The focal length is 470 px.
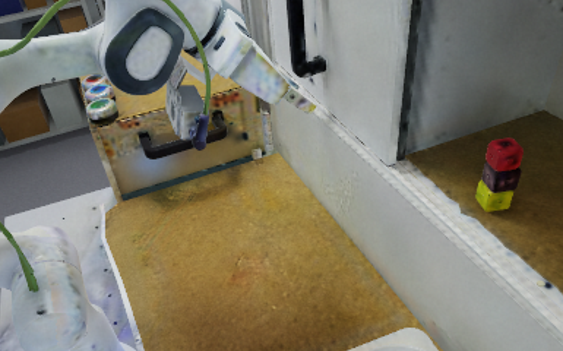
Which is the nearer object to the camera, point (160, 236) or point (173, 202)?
point (160, 236)

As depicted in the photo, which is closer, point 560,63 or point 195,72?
point 195,72

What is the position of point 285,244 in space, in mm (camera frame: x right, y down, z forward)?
(7, 151, 1025)

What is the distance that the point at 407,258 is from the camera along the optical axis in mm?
822

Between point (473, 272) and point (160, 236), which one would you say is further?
point (160, 236)

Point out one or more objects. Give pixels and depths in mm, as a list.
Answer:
- red block [508, 152]: 658 mm
- sliding cabinet door [350, 43]: 821 mm
- yellow block [489, 205]: 708 mm

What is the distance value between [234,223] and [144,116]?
0.335m

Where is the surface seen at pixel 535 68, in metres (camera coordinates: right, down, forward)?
(0.430, -0.182, 0.852)

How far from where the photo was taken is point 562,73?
86.7cm

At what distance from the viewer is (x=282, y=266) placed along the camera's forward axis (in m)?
0.975

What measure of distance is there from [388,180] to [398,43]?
22.7 cm

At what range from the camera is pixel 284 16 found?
1.058 m

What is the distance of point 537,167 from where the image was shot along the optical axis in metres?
0.792

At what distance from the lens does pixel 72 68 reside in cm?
66.9

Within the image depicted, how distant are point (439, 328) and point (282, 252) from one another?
34.7cm

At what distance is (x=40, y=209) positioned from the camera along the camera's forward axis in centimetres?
152.1

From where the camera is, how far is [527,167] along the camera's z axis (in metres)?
0.794

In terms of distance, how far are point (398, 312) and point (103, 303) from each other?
750 mm
